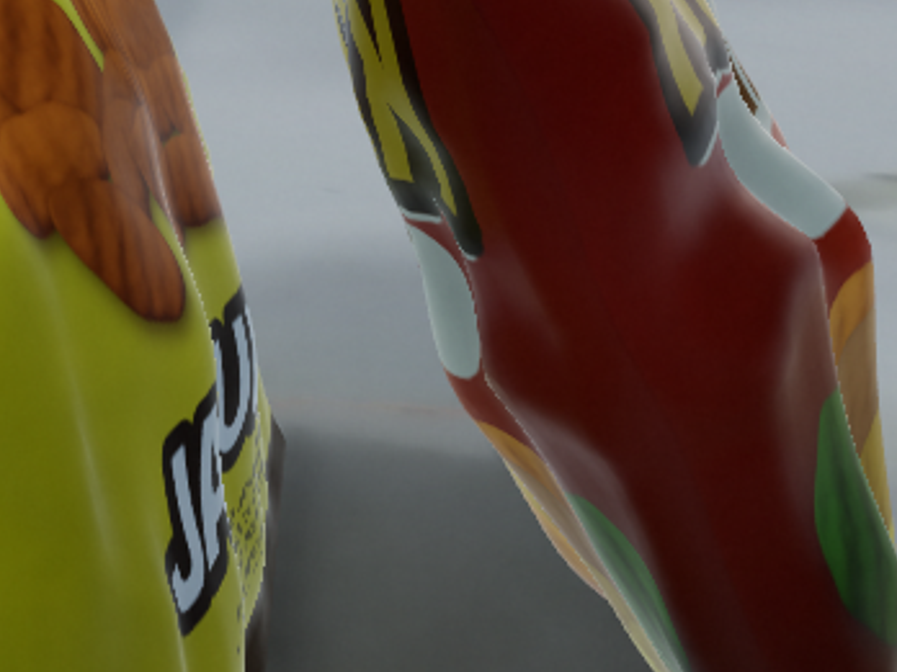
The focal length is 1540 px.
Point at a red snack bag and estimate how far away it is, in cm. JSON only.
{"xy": [666, 178], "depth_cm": 10.5}
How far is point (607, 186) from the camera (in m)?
0.101
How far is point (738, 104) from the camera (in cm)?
13.5
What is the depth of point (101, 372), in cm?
15.1
